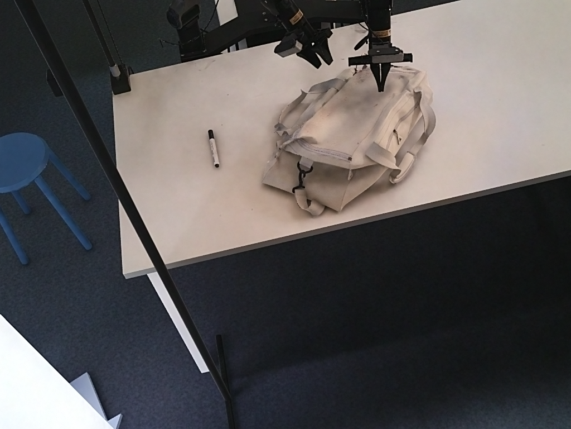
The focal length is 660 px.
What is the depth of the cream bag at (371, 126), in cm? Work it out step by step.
Real span: about 50.1 cm
Endpoints: (263, 176), (433, 98)
Span in the image = sqrt((433 - 263)^2 + (176 - 98)^2) = 187 px
Depth = focal length * real span / span in the image = 660 * 50.1 / 187 = 176.8 cm
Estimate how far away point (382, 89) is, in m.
1.738
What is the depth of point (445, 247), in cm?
247.7
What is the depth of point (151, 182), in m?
1.838
